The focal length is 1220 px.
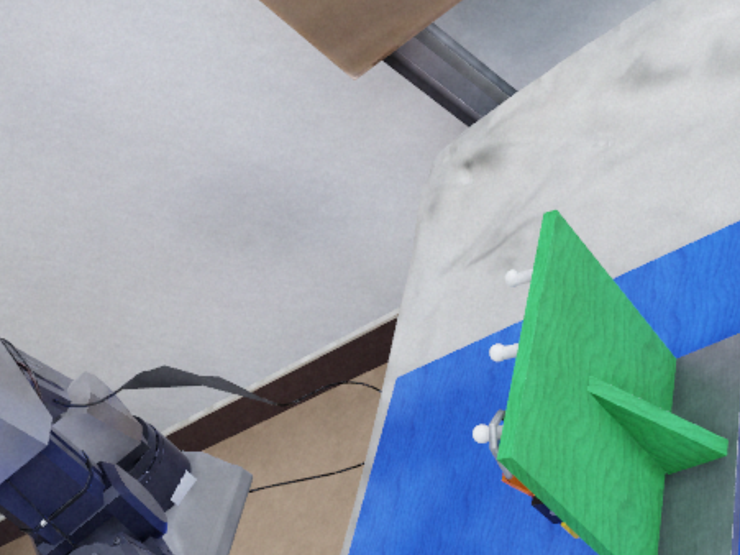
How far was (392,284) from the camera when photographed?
2.048 meters

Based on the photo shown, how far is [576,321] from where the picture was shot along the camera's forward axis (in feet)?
2.464

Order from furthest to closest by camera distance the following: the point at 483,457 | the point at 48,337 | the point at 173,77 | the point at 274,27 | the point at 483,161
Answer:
the point at 48,337, the point at 173,77, the point at 274,27, the point at 483,161, the point at 483,457

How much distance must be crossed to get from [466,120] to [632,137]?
0.457 m

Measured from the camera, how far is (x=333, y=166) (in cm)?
183.6

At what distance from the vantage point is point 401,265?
199.6cm

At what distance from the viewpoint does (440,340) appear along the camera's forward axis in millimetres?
1230

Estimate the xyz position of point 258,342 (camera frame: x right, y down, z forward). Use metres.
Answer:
(-0.208, 0.122, 2.310)

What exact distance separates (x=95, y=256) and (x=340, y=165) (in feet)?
1.950

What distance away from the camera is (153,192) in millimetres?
2005

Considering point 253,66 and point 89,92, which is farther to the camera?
point 89,92

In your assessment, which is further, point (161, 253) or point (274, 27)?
point (161, 253)

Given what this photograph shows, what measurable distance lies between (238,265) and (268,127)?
379 mm

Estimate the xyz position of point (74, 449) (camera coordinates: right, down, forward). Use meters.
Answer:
(-0.205, 0.120, 0.865)

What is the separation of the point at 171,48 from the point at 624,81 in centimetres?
76.6

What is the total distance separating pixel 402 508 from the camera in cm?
107.0

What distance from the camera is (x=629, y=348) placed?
0.801 m
